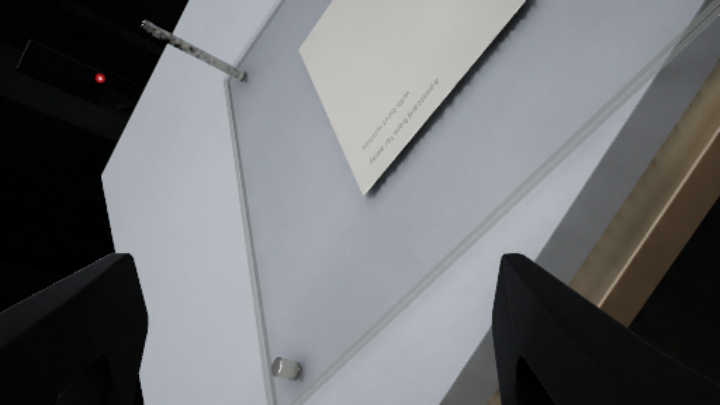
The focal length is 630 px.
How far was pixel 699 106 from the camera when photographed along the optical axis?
0.172 metres

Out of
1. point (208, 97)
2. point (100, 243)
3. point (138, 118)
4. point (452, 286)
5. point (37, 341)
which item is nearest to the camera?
point (37, 341)

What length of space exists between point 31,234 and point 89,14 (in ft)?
1.730

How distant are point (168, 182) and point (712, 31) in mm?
366

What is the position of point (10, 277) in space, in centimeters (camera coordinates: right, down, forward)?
(-74.6, 16.1, 133.4)

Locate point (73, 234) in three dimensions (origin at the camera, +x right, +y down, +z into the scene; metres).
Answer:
(-0.672, 0.074, 1.469)

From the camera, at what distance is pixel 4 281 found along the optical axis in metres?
1.312

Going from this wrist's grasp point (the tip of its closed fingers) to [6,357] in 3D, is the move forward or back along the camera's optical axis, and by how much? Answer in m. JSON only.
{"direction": "back", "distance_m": 0.034}

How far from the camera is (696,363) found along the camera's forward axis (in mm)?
698

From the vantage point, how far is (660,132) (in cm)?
17.3

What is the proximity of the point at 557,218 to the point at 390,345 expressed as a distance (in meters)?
0.071

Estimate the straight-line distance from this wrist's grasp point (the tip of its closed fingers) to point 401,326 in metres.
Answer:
0.118

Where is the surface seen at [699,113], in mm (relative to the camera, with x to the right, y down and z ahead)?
(93, -24, 171)

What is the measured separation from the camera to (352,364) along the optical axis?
0.219 meters

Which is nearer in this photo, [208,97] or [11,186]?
[208,97]

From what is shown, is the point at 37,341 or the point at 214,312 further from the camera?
the point at 214,312

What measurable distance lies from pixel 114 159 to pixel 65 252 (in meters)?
1.007

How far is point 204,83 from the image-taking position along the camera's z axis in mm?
461

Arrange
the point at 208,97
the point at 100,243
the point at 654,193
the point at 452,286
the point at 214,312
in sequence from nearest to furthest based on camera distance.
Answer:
the point at 654,193, the point at 452,286, the point at 214,312, the point at 208,97, the point at 100,243

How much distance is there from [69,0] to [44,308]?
1.324 meters

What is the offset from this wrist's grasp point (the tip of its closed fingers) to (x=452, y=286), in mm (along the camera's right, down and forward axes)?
(35, 13, 101)

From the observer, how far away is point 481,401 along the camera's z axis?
190 millimetres

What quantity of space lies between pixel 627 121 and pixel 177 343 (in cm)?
26.2

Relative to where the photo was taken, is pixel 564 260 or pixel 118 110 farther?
pixel 118 110

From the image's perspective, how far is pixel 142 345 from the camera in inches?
3.69

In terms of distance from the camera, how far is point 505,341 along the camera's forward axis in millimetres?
87

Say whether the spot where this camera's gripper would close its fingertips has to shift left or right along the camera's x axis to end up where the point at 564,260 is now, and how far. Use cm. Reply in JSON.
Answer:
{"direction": "right", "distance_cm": 6.5}
